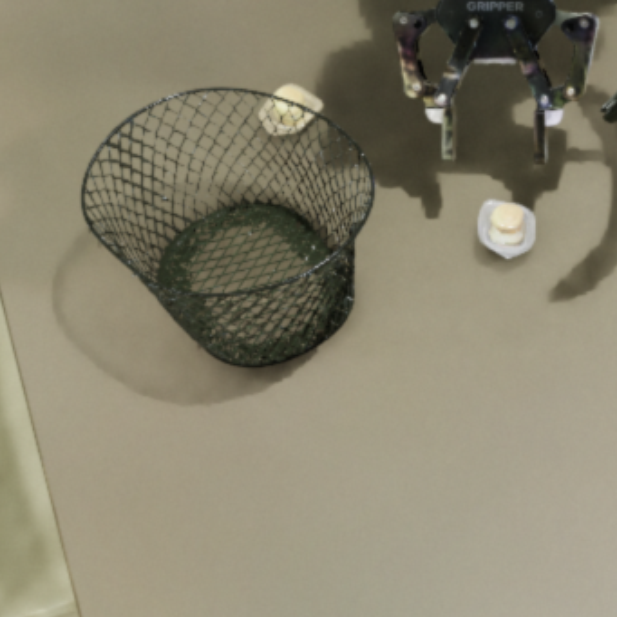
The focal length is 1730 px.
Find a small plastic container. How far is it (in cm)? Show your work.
Position in the image: (502, 232)
Edge pixels: (479, 214), (533, 241)
Size in the image = √((533 − 479)² + (241 − 214)²) = 60 px
True size ≈ 4.3 cm
Depth = focal length × true size ÷ size in the image = 1730 × 4.3 ÷ 60 = 124.0 cm
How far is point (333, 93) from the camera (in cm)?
134.2
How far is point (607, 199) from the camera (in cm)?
125.8
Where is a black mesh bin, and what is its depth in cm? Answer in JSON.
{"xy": [286, 218], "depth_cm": 125.9}
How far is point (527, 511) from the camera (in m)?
1.09
